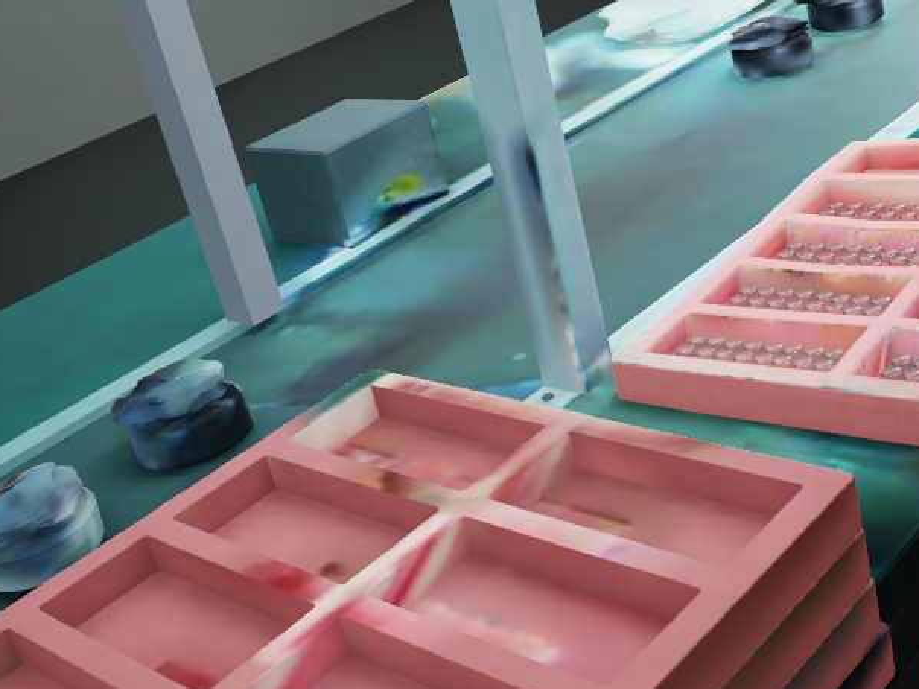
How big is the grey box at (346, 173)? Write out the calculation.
Real span ≈ 18.5 cm
Endpoints: (261, 201), (437, 145)
Apparent span = √((437 − 261)² + (201 − 145)²) = 185 px
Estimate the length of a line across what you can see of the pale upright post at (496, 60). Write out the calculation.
Real span ≈ 5.0 cm
Endpoints: (467, 67), (544, 49)
Apparent span = √((544 − 467)² + (67 − 49)²) = 79 px
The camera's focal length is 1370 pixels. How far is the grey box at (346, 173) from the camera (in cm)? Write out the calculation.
Depth = focal length × real span / apparent span = 1370 × 18.5 / 185 = 137.0 cm
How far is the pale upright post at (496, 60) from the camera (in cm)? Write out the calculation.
Depth = focal length × real span / apparent span = 1370 × 5.0 / 79 = 86.7 cm
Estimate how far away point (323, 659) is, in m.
0.576
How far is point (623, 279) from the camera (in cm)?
112.6
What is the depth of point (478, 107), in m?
0.881
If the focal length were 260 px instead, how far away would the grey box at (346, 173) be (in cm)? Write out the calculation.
Depth = focal length × real span / apparent span = 260 × 18.5 / 185 = 26.0 cm
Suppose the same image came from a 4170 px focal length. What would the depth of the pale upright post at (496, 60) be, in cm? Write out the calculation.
Depth = focal length × real span / apparent span = 4170 × 5.0 / 79 = 263.9 cm
